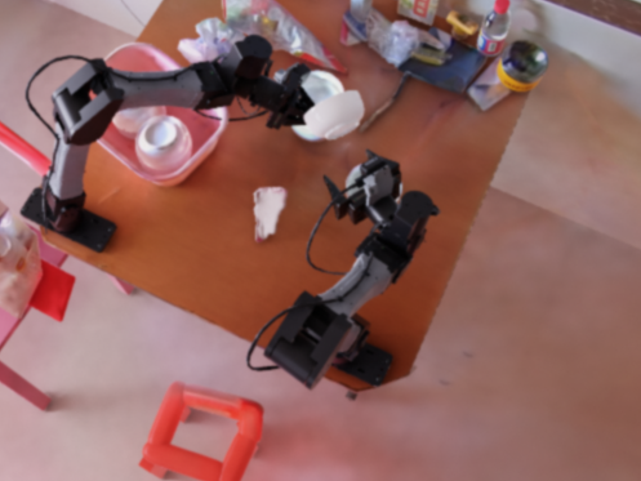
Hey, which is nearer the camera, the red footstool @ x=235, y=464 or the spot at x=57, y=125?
It looks like the spot at x=57, y=125 is nearer.

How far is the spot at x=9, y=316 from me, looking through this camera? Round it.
It's 2.1 meters away.

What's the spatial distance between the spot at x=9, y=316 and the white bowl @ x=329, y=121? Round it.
Looks like 1.0 meters.

